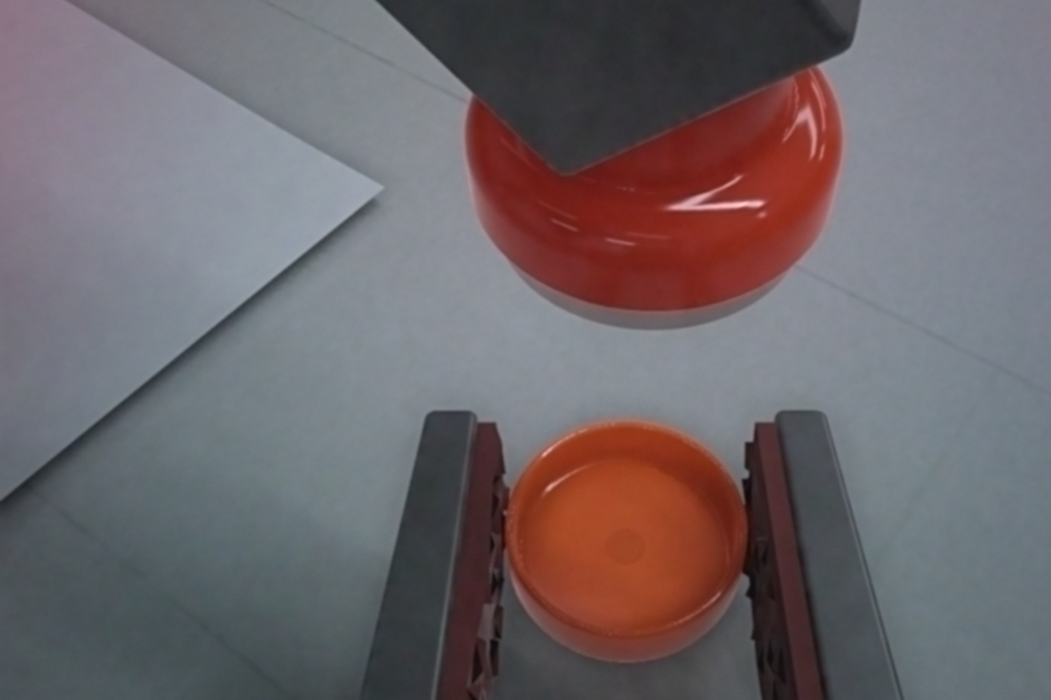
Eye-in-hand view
### To grasp the orange cap seen at (644, 534), what opening width is needed in inches? Round it. Number only.
1

### What's the range from the camera to the orange cap seen at (644, 534) in inches? Round it. Number only.
5

